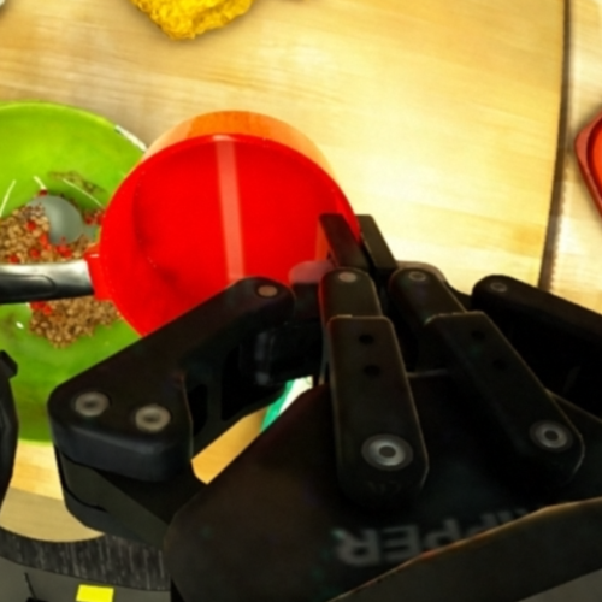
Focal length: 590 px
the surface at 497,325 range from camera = 126 millimetres.
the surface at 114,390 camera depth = 90 millimetres.
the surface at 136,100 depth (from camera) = 356 millimetres.
